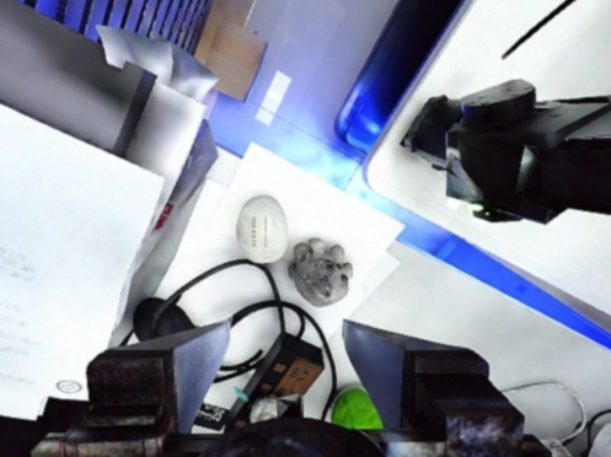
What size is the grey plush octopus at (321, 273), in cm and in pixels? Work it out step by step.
Physical span ~ 7.0 cm
Edge pixels: (308, 247), (335, 301)
Span in pixels = sqrt((335 - 308)**2 + (301 - 247)**2) = 60 px
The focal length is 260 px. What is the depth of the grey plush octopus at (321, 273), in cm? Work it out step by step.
Distance = focal length * physical span / span in pixels = 260 * 7.0 / 60 = 30.3 cm
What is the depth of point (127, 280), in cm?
24.9
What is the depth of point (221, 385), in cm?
40.4
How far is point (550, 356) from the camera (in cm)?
39.6
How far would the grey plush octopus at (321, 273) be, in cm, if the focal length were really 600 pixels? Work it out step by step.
Distance = focal length * physical span / span in pixels = 600 * 7.0 / 60 = 70.0 cm
